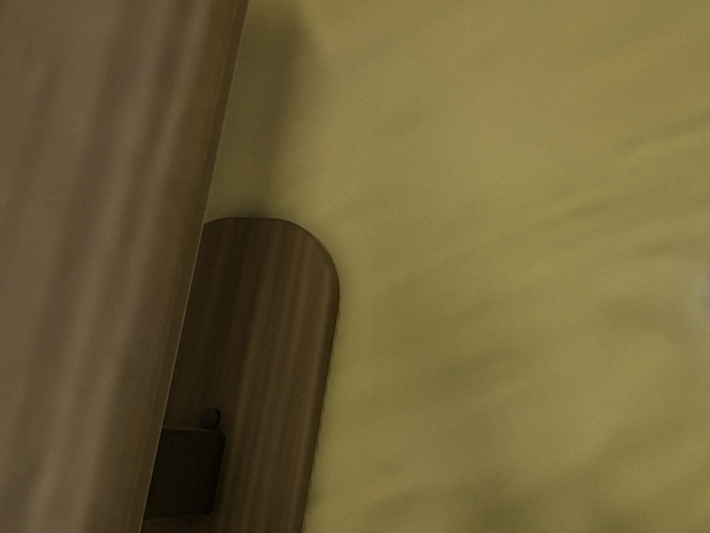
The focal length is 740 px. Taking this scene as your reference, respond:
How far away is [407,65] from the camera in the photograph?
0.648 feet

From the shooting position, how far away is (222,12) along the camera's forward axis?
14.6 cm

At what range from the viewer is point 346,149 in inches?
7.85

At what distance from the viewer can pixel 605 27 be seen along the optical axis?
177mm

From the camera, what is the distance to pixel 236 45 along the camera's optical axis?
0.506ft

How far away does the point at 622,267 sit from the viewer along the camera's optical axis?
161mm

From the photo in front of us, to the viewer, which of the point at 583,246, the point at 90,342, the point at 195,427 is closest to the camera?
the point at 90,342

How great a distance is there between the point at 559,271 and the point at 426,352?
0.036 meters

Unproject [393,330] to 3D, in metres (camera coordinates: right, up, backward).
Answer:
(0.010, -0.016, -0.181)

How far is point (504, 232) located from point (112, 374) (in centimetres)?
9.2

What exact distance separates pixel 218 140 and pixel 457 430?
82mm

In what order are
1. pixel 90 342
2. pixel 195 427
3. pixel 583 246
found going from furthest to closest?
pixel 195 427, pixel 583 246, pixel 90 342

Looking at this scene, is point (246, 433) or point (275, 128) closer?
point (246, 433)

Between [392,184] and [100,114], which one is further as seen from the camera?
[392,184]

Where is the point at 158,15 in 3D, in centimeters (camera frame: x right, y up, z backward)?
(-3.8, 4.8, -14.6)

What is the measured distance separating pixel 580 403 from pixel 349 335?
0.059 metres

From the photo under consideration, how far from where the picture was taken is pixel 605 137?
170 millimetres

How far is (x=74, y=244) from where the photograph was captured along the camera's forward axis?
0.138 m

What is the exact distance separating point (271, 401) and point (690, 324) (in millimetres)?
98

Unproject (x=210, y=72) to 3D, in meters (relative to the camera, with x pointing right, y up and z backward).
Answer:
(-0.027, 0.037, -0.144)

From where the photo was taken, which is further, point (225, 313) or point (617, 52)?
point (225, 313)

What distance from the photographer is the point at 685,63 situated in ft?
0.546

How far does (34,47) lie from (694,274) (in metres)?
0.141
